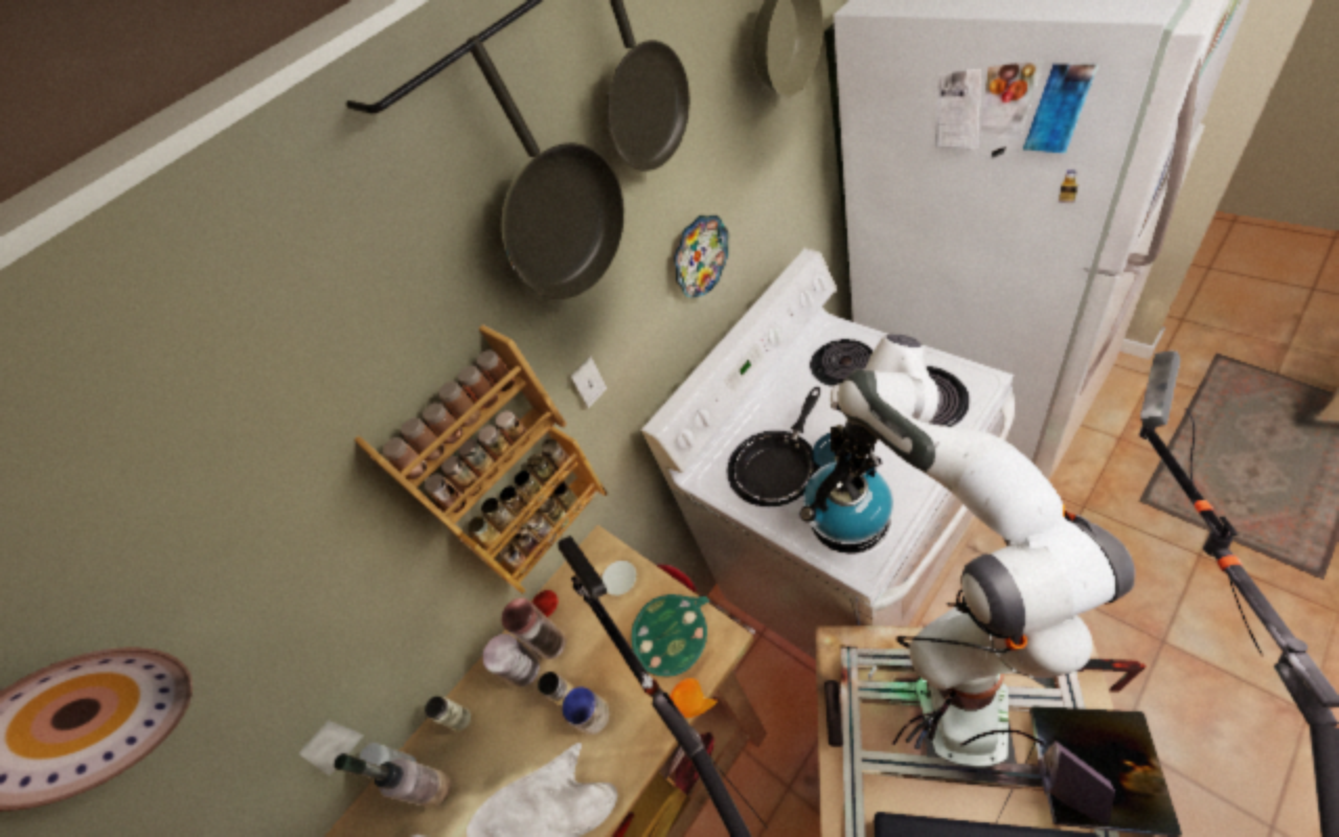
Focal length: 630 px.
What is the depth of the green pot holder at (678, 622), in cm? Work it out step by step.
Actual span ≈ 19.4 cm
Opposite edges: (667, 677), (671, 594)
Span in the image = √((671 - 667)² + (677 - 594)²) = 83 px
Distance = focal length · actual span / span in the image = 630 · 19.4 / 83 = 147.3 cm
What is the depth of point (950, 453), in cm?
94.5
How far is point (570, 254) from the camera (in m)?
1.243
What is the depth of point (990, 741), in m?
1.271
